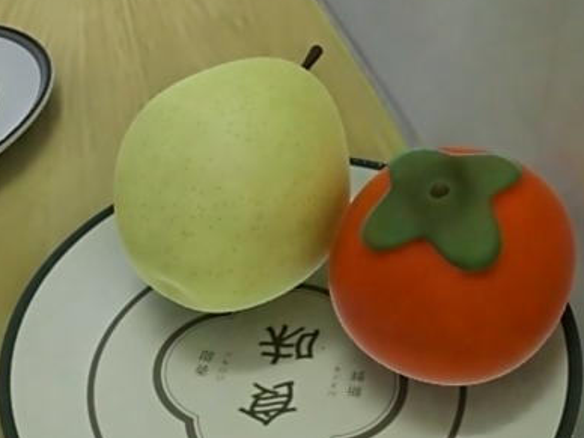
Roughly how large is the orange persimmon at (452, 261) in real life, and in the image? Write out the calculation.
Actual span ≈ 6.6 cm
Opposite edges: (428, 382), (475, 149)
Span in pixels = √((475 − 428)² + (382 − 149)²) = 238 px
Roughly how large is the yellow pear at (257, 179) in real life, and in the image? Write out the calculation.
Actual span ≈ 7.3 cm
Opposite edges: (114, 216), (348, 157)
Span in pixels = √((348 − 114)² + (216 − 157)²) = 241 px
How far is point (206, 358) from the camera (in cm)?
24.6
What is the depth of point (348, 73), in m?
0.380
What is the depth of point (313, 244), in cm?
22.8
